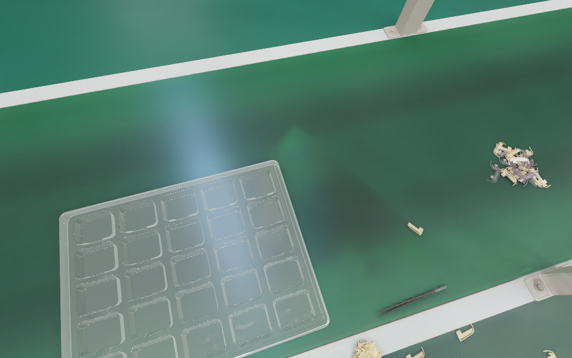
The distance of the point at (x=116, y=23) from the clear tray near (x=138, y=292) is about 63 cm.
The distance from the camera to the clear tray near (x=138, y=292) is 47 cm.
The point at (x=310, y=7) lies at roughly 76 cm from the camera.
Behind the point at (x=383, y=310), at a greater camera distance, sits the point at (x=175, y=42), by 21 cm.
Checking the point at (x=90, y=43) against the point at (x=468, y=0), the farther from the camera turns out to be the point at (x=468, y=0).
